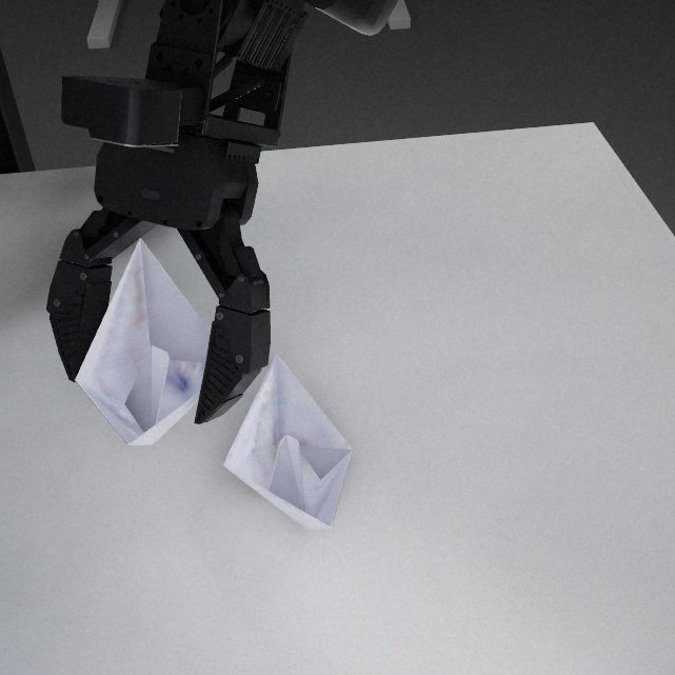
How far is it from the pale lavender paper boat at pixel (276, 427) over to the spot at (130, 128)? Answer: 0.30 meters.
I need to know which is nearer the camera, the pale lavender paper boat at pixel (276, 427) or the spot at (247, 306). Answer: The spot at (247, 306).
Give me the difference in range between the spot at (4, 85) and the spot at (130, 128), the first being farther. Answer: 0.65 meters.
